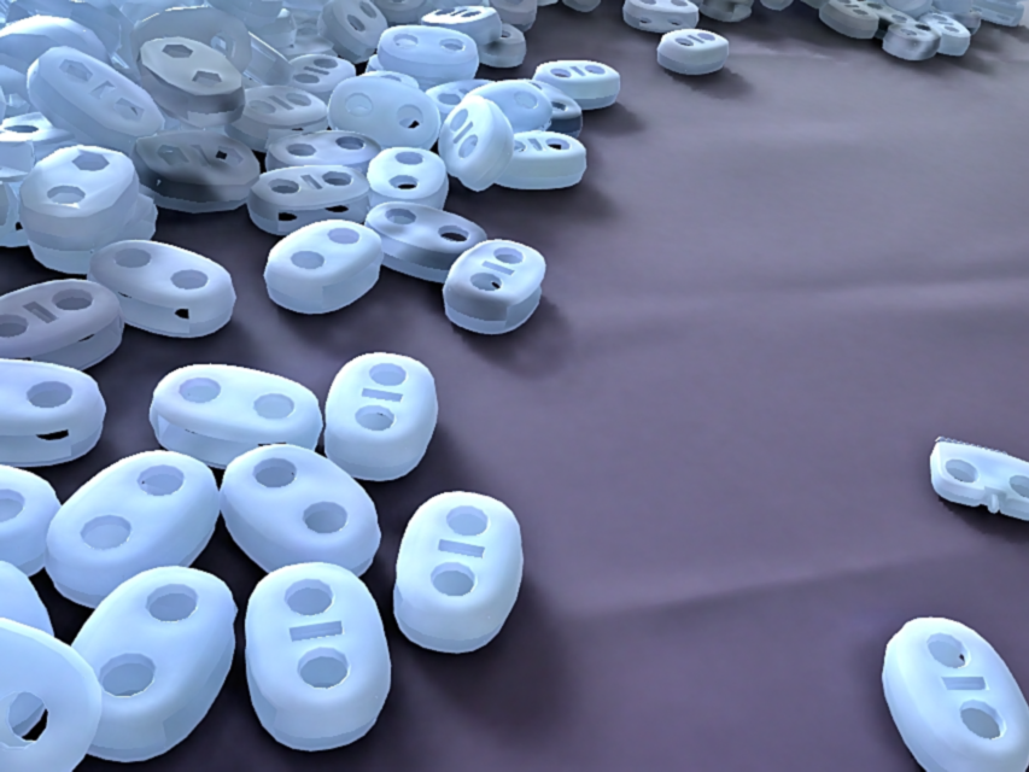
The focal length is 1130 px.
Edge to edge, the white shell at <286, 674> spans 1.5 centimeters.
